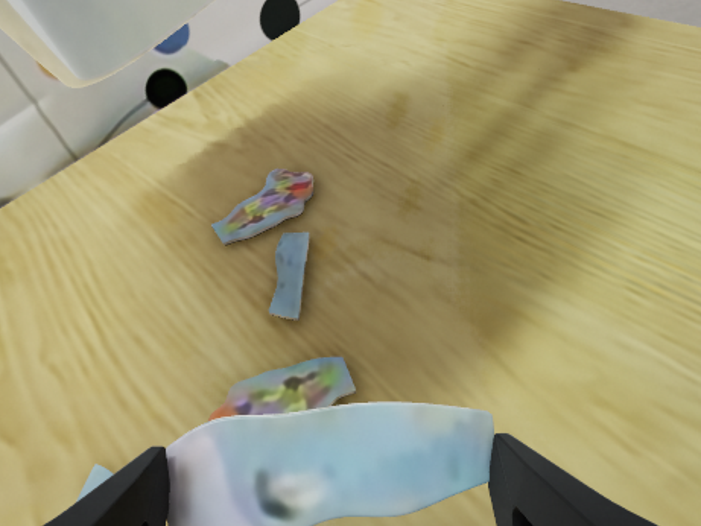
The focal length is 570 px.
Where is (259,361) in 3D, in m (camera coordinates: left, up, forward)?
(0.041, -0.044, 0.255)

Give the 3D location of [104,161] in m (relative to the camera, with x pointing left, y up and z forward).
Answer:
(0.174, 0.072, 0.390)

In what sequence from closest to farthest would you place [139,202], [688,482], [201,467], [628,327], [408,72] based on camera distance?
[201,467]
[688,482]
[628,327]
[139,202]
[408,72]

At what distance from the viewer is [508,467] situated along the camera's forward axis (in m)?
0.11

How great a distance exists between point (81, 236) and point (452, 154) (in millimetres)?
228

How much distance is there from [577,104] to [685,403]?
186mm

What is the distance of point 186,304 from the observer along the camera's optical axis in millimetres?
286

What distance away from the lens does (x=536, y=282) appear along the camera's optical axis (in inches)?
10.05

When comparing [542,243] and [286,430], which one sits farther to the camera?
[542,243]

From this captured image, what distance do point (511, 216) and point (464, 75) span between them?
0.13 metres

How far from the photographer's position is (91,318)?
0.960 feet

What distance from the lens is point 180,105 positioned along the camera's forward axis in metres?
0.42

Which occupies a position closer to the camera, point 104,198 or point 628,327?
point 628,327

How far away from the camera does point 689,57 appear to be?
33.8 centimetres

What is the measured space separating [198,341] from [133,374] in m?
0.03

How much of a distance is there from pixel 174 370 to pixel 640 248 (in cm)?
21.7

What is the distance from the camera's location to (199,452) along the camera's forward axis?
0.12 metres

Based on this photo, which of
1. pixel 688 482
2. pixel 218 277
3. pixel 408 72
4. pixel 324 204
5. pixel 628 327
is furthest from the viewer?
pixel 408 72

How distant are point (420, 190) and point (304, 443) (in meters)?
0.21

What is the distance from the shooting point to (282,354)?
255mm

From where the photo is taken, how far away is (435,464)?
0.405 feet

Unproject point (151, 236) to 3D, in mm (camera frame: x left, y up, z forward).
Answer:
(117, 16, 327)
